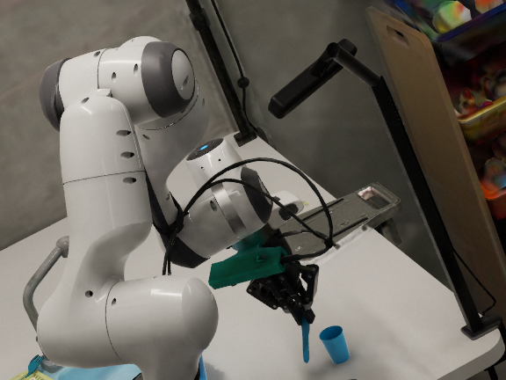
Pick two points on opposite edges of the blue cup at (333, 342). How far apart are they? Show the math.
Real size: about 6.3 cm
Edge pixels: (329, 327), (340, 363)
Size in pixels = sqrt((340 - 329)^2 + (363 - 327)^2) = 38 px
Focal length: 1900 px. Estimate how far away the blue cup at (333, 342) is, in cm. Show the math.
Distance from the camera = focal length * real size / size in pixels = 1900 * 6.3 / 38 = 315.0 cm
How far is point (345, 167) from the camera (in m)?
4.258
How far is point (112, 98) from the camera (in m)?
2.508
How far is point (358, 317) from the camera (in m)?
3.263
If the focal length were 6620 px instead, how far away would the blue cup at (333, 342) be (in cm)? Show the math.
Distance from the camera = focal length * real size / size in pixels = 6620 * 6.3 / 38 = 1097.5 cm
